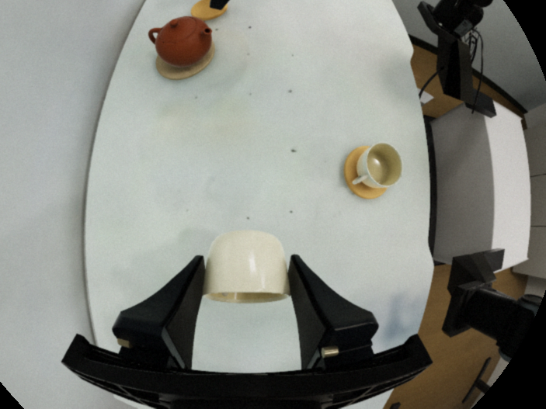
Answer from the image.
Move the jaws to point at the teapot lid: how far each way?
9.7 centimetres to the left, 22.7 centimetres up
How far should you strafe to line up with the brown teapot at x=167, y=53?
11.3 centimetres to the left
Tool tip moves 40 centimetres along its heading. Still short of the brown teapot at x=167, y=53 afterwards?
No
